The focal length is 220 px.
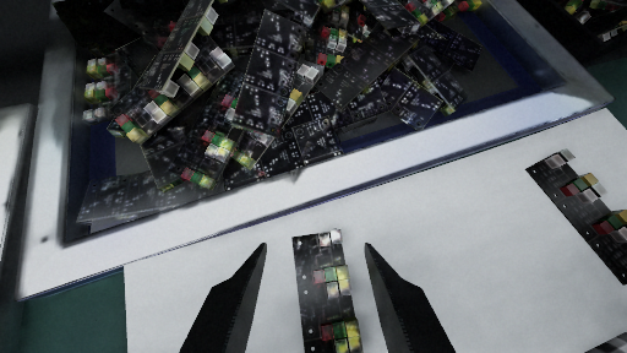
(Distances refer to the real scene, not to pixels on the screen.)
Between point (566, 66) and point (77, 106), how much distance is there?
1.607 feet

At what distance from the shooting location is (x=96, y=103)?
22.4 centimetres

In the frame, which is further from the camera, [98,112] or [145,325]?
[98,112]

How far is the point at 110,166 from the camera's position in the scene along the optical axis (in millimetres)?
204

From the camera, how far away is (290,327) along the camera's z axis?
0.505 feet

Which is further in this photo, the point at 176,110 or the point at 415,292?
the point at 176,110

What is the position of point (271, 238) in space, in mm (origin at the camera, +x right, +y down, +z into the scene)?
(-33, 49, 172)

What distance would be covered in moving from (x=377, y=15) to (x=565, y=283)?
0.27 m

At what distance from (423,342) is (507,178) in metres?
0.20

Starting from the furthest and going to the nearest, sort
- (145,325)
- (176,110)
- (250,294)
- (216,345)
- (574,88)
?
(574,88) → (176,110) → (145,325) → (250,294) → (216,345)

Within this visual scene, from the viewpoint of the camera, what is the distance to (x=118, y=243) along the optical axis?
163mm

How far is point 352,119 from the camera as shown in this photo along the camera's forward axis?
20.1cm

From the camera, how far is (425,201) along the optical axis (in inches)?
7.30

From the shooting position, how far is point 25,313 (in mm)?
163

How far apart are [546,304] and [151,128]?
0.34 m

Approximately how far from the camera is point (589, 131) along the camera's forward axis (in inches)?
8.30

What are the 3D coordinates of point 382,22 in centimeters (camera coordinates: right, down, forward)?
(6.3, -14.0, 19.7)

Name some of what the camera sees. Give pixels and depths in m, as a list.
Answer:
- blue edged tray (534,98): 0.207 m
- circuit board strip (252,103): 0.177 m
